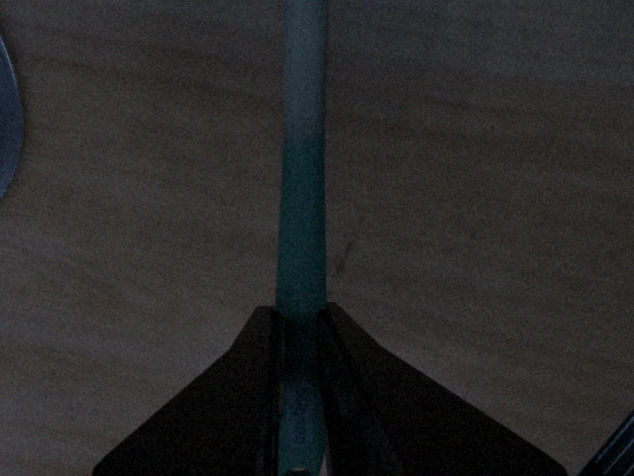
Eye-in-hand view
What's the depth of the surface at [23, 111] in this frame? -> It's 19.4 cm away.
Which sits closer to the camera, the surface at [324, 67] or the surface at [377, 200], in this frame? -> The closer one is the surface at [324, 67].
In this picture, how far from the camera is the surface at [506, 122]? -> Maybe 19.8 cm.
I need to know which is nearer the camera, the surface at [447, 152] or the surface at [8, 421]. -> The surface at [447, 152] is closer.
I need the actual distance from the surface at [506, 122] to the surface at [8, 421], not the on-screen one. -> They're about 27.4 cm apart.
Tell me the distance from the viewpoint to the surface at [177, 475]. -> That's 7.4 cm.
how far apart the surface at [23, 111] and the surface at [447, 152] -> My estimate is 14.6 cm.
